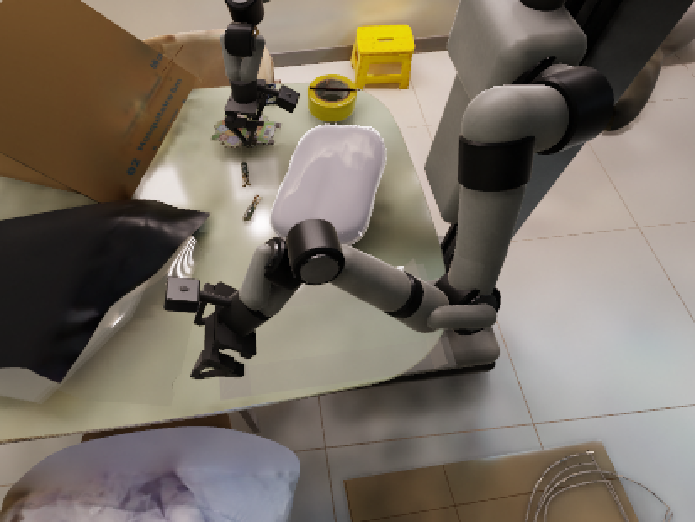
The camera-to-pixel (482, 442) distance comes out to 143.0 cm.
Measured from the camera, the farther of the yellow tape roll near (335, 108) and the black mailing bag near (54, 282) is the yellow tape roll.
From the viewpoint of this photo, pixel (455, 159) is 84.6 cm away.
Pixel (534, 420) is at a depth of 148.4 cm.
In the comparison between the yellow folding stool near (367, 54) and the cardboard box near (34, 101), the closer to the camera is the cardboard box.
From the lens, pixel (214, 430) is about 90.1 cm away.
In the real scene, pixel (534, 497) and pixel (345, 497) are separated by 56.2 cm, point to point.
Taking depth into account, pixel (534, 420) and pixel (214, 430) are 107.2 cm apart.
